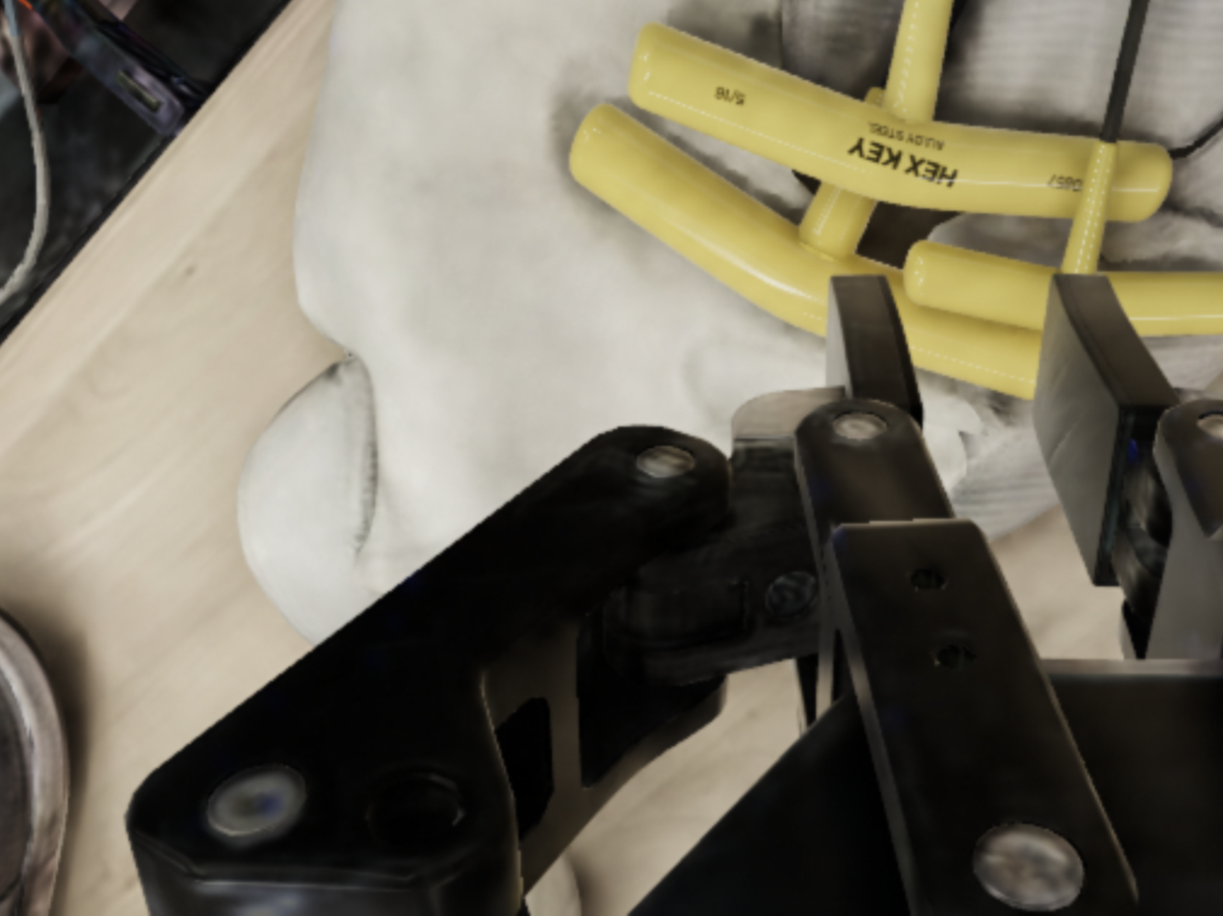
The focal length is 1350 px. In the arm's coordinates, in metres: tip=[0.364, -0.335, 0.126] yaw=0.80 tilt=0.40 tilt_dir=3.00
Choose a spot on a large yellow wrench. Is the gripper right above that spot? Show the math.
Large yellow wrench: at (938, 168)
Spot straight below the gripper: (1002, 263)
Gap right in the image ~ -0.015 m
Gap up in the image ~ 0.021 m
Image right, in the arm's axes = (cos(yaw), sin(yaw)) = (cos(0.80), sin(0.80)) = (0.697, 0.717)
Image up, in the arm's axes = (-sin(yaw), cos(yaw)) = (-0.717, 0.697)
Move = gap right * image right + gap up * image up = -0.015 * (0.697, 0.717) + 0.021 * (-0.717, 0.697) = (-0.026, 0.004) m
Goal = tip + move = (0.364, -0.335) + (-0.026, 0.004) = (0.338, -0.331) m
Distance to move = sqrt((-0.026)**2 + 0.004**2) = 0.026 m
Lined up (within 0.02 m)? 0.026 >= 0.02, so no
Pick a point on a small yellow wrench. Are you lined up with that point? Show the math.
Small yellow wrench: at (1161, 301)
Spot straight below the gripper: (1002, 263)
Gap right in the image ~ 0.036 m
Gap up in the image ~ -0.008 m
Image right, in the arm's axes = (cos(yaw), sin(yaw)) = (cos(0.80), sin(0.80)) = (0.697, 0.717)
Image up, in the arm's axes = (-sin(yaw), cos(yaw)) = (-0.717, 0.697)
Move = gap right * image right + gap up * image up = 0.036 * (0.697, 0.717) + (-0.008) * (-0.717, 0.697) = (0.031, 0.020) m
Goal = tip + move = (0.364, -0.335) + (0.031, 0.020) = (0.395, -0.315) m
Distance to move = sqrt(0.031**2 + 0.020**2) = 0.037 m
Lined up (within 0.02 m)? 0.037 >= 0.02, so no
